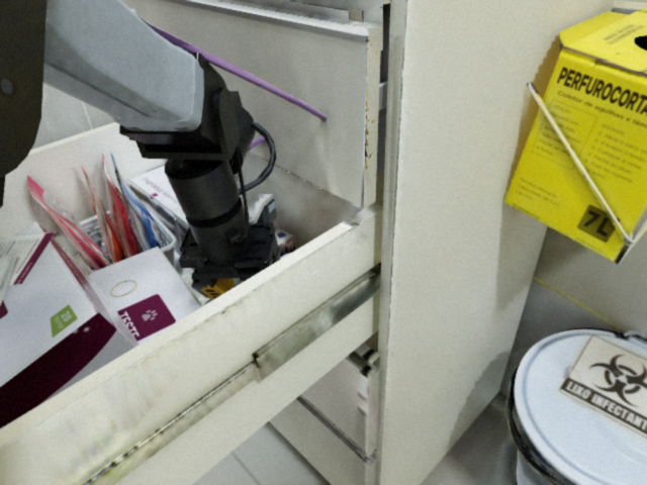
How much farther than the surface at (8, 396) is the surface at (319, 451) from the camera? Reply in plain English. It's 538 mm deeper.
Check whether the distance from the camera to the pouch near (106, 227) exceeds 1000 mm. No
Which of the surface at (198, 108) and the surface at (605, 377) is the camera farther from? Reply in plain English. The surface at (605, 377) lies farther out.
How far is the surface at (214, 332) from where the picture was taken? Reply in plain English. Somewhere near 422 mm.
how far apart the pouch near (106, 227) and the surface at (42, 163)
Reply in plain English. That's roughly 142 mm.
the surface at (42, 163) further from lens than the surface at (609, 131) Yes
